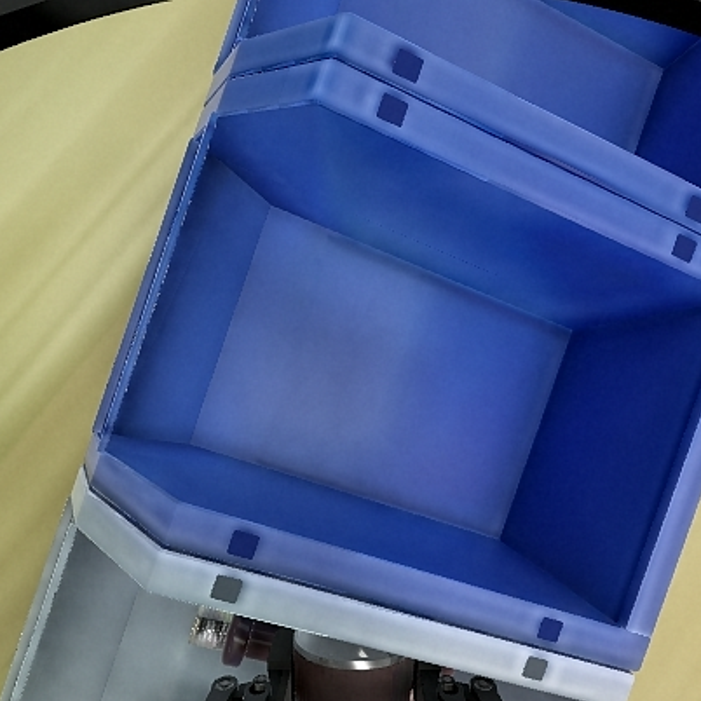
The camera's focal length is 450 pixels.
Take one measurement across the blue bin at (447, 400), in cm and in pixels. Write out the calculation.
Actual size ~ 12.3 cm
Edges: (347, 594), (507, 143)
Size in the image = sqrt((507 - 347)**2 + (594 - 143)**2) = 479 px
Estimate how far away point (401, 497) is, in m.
0.194
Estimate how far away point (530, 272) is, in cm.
15.8
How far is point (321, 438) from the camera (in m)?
0.187
